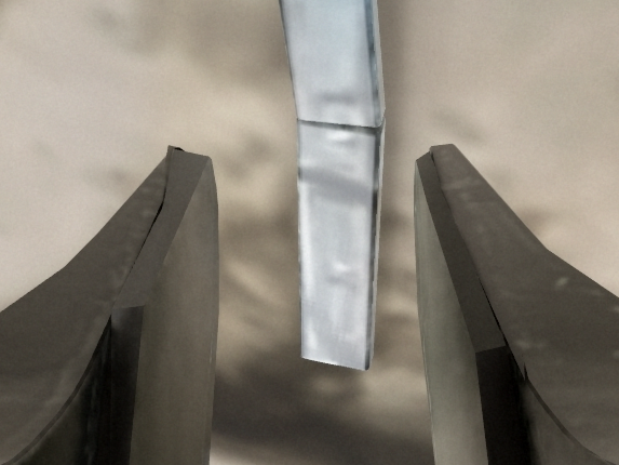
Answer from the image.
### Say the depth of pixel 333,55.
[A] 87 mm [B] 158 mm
B

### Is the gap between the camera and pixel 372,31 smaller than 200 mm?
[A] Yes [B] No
A

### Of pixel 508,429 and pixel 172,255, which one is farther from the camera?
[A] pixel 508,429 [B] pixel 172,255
B

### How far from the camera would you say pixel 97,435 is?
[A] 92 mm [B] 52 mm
A

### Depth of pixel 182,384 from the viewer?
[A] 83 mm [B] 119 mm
B

